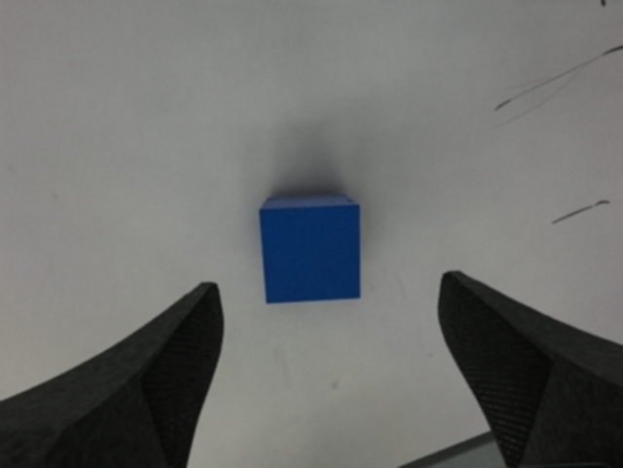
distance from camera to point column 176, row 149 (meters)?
0.198 m.
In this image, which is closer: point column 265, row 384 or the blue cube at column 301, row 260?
The blue cube at column 301, row 260 is closer.
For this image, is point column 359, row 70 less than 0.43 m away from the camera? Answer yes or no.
yes
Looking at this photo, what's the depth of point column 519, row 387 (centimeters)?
7.5 cm or so.
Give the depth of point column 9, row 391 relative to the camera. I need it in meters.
It's 0.229 m away.
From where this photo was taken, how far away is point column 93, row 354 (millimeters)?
Roughly 225 mm.
